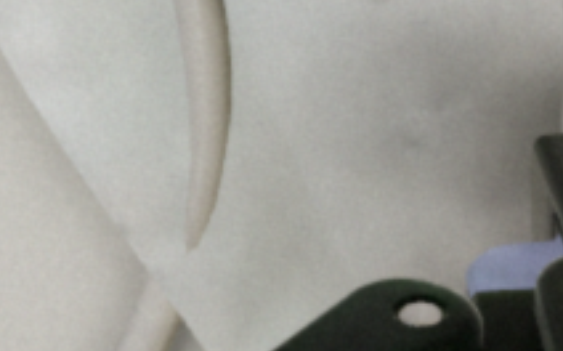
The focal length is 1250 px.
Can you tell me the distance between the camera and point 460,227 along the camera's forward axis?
199mm

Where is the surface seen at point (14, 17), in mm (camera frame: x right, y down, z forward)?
(-38, -23, 180)

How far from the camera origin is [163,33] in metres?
0.18

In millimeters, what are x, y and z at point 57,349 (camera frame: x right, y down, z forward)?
(-38, 30, 216)

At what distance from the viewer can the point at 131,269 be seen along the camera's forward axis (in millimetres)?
209

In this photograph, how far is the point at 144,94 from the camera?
188mm

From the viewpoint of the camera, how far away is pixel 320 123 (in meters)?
0.19

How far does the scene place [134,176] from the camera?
192 mm

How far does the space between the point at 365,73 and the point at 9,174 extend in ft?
0.20

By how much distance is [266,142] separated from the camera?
0.640ft

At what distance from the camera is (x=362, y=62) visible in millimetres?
188

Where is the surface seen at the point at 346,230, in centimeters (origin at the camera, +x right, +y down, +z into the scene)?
(1.0, 0.9, 20.2)

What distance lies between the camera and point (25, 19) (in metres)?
0.18

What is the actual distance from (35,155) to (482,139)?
71mm
